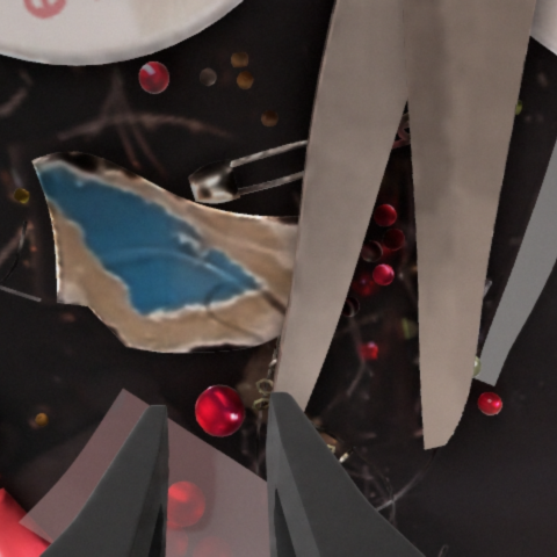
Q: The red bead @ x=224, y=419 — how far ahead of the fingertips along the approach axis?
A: 0.5 cm
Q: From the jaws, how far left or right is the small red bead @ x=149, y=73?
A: Left: 1.0 cm
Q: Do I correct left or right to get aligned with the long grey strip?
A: Right
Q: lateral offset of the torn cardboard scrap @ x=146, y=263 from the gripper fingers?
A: Left: 1.2 cm
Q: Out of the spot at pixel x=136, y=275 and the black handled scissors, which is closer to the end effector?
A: The spot at pixel x=136, y=275
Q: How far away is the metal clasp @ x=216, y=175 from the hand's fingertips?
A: 4.1 cm
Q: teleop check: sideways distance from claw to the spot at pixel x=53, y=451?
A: Left: 3.3 cm
